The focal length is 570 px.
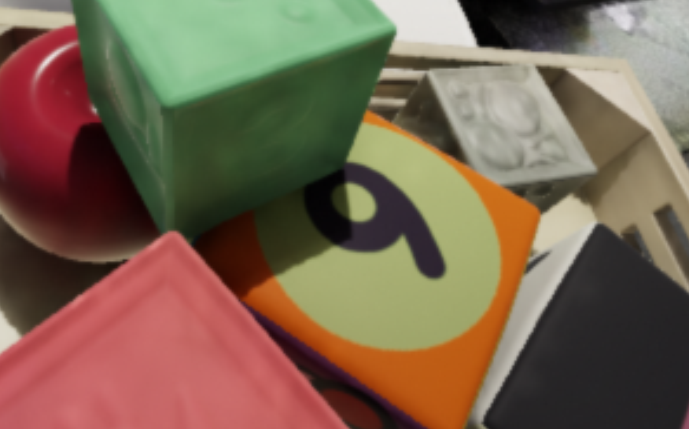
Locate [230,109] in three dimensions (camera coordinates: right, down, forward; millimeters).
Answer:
(-23, -22, 111)

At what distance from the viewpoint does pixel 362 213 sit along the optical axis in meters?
0.16

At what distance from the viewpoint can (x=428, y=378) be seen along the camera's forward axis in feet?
0.47

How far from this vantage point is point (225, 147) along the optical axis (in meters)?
0.12

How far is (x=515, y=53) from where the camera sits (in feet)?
0.82

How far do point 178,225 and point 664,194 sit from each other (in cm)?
20.9

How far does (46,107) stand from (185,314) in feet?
0.28

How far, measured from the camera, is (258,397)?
0.332ft

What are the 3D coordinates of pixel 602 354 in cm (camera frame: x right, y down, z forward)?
(6.5, 3.3, 15.9)

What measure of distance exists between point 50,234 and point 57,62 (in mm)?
50

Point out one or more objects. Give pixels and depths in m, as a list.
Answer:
- red toy [116,397]: 0.094 m
- green cube [215,64]: 0.105 m

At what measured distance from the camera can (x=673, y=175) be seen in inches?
9.72

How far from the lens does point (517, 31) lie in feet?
1.51

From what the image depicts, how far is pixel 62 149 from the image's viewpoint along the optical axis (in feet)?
0.48

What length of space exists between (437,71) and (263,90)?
0.13 meters
